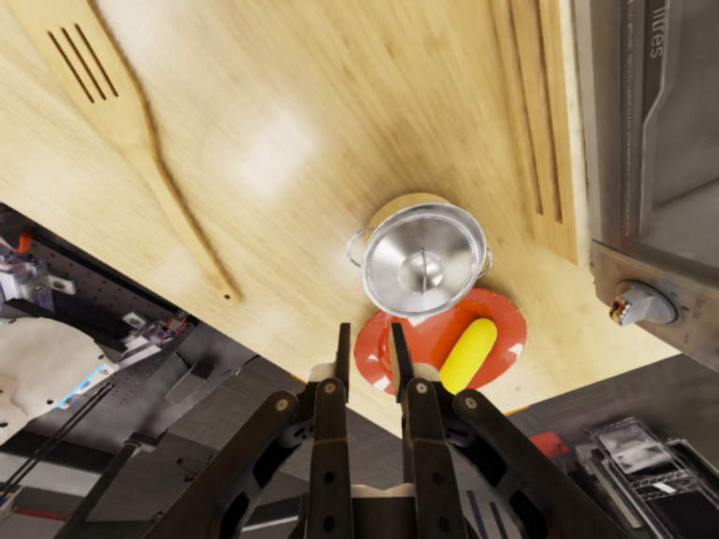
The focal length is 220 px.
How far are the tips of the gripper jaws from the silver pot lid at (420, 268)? 10.9 cm.
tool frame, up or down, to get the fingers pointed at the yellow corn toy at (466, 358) Down.
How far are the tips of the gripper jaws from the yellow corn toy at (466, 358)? 25.3 cm.
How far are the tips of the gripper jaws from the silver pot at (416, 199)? 13.5 cm.
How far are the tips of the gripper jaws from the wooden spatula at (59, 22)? 32.6 cm.
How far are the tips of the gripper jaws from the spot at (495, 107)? 22.9 cm.
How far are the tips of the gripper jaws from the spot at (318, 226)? 16.0 cm.
